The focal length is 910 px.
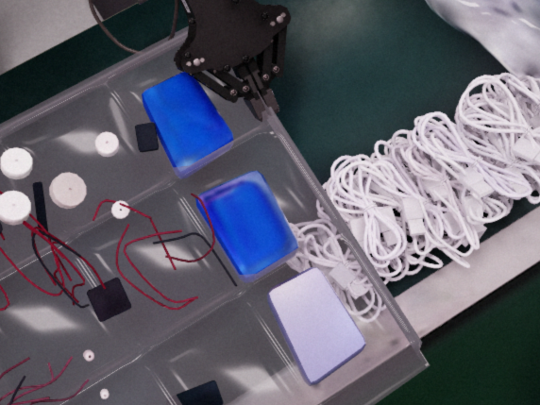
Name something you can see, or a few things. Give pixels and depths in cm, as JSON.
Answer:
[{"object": "blue battery pack", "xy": [260, 217], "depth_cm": 67.7}]

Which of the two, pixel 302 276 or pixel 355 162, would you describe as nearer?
pixel 302 276

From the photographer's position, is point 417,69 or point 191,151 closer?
point 191,151

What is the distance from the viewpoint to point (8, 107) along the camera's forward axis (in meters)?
0.792

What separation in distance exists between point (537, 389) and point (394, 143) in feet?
0.757

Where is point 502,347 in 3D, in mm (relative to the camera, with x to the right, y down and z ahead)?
(191, 119, 750)

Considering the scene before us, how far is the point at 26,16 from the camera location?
4.391 feet

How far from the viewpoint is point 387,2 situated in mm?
841

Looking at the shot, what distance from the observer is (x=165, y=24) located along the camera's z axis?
823mm

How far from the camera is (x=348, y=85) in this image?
81.3cm

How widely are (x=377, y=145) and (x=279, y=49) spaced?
0.376 ft

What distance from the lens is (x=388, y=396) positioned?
733 mm

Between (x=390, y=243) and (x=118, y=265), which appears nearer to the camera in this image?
(x=118, y=265)

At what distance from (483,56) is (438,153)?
0.167 metres

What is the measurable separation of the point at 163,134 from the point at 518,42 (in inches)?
12.55

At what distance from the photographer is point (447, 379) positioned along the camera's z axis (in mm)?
740

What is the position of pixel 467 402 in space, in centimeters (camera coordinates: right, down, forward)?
(15.9, 16.1, 73.5)

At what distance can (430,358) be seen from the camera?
0.744m
